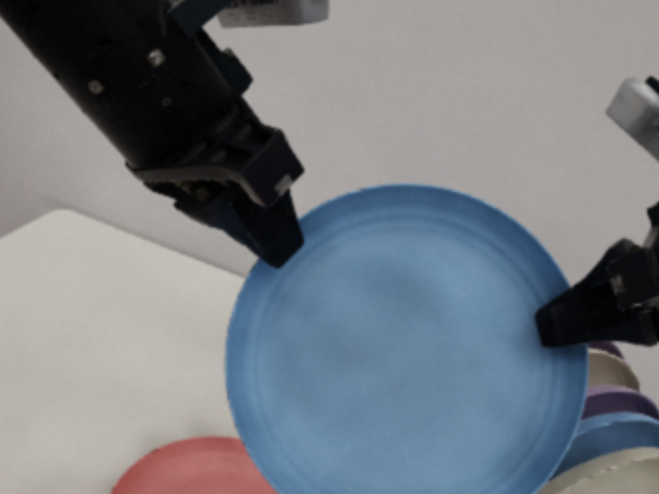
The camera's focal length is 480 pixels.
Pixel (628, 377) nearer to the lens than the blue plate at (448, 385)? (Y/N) N
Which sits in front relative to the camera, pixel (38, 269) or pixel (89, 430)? pixel (89, 430)
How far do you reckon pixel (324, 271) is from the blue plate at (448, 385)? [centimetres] 9.8 cm
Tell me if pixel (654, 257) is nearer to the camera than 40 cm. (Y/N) Y
